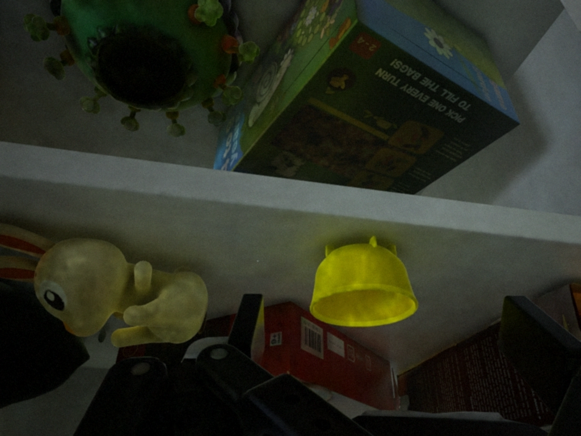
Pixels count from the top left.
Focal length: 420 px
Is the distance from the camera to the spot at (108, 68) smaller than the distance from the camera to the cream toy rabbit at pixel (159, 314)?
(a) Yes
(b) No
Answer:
b
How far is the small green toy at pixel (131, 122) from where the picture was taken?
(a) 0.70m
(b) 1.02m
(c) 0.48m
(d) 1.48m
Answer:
c
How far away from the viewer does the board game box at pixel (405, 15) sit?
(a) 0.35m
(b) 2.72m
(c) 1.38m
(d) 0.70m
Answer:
a
